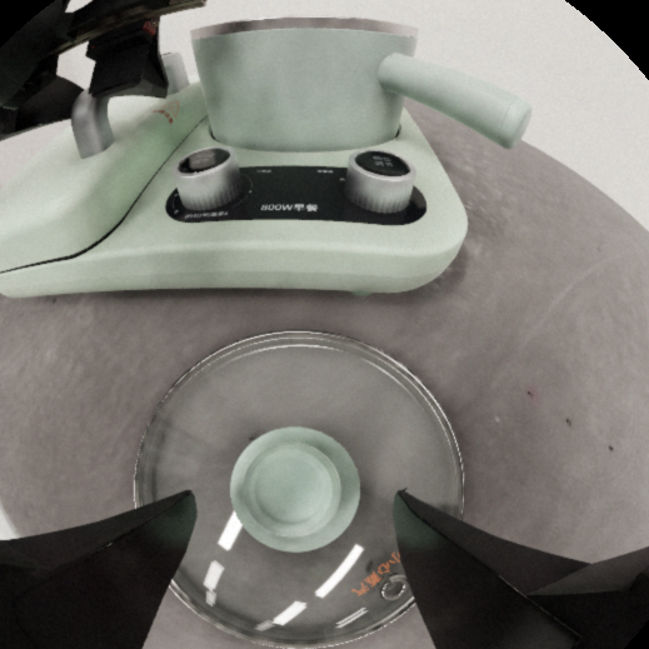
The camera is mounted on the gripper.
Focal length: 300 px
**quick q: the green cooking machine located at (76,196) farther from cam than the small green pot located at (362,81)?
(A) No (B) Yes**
A

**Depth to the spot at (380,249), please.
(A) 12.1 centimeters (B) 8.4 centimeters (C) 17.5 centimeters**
A

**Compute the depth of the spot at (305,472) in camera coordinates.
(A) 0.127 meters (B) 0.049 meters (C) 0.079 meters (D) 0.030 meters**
C

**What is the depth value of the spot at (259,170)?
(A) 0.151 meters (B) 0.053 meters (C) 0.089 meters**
A

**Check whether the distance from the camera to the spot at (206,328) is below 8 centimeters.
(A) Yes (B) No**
B

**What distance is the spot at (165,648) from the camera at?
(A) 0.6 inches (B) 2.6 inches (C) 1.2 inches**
B

